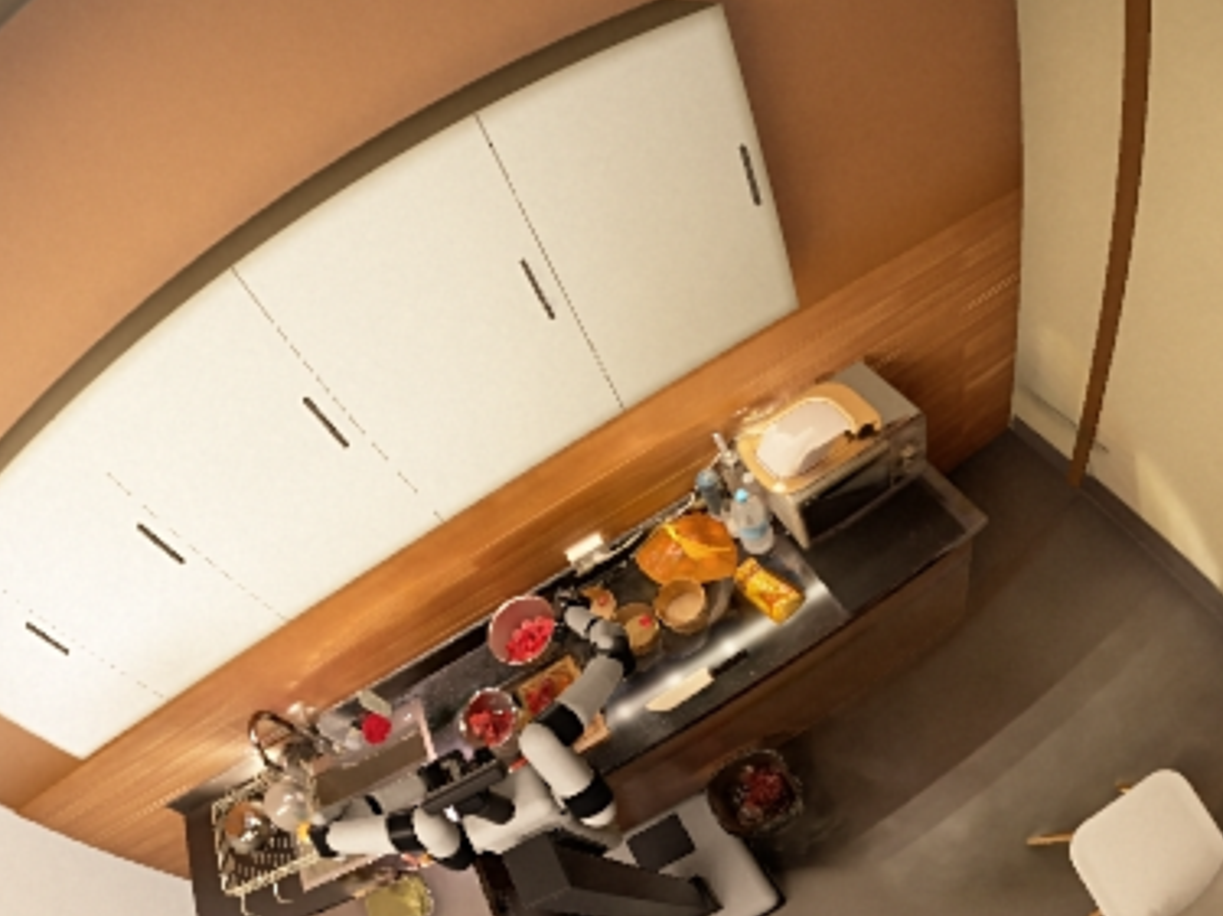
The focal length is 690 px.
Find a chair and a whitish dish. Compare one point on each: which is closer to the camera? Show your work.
Chair: pixel (1165, 868), depth ≈ 126.6 cm
Whitish dish: pixel (797, 425), depth ≈ 186.8 cm
Comparison: 126.6 < 186.8
Closer: chair
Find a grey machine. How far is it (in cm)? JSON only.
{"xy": [816, 516], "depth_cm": 179.8}
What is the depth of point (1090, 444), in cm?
235.4
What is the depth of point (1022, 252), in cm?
217.4
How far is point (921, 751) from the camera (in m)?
2.102
